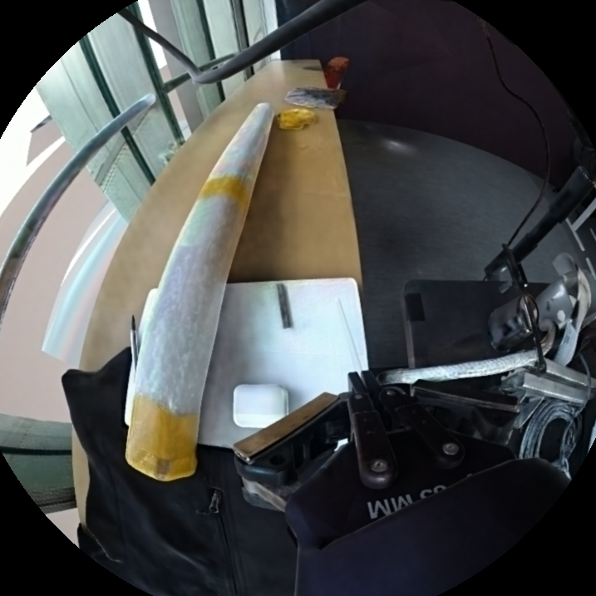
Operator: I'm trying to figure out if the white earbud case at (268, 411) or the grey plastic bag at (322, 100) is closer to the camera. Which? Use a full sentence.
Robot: Measured from the camera, the closer of the white earbud case at (268, 411) and the grey plastic bag at (322, 100) is the white earbud case.
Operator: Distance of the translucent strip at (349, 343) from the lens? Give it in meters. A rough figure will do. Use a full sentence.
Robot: Looking through the camera, the translucent strip at (349, 343) is about 0.18 m away.
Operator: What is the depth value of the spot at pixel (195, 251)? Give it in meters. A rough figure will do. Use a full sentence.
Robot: The distance from the camera to the spot at pixel (195, 251) is 0.23 m.
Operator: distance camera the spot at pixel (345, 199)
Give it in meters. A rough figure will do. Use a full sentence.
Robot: From the viewpoint of this photo, the spot at pixel (345, 199) is 0.37 m away.
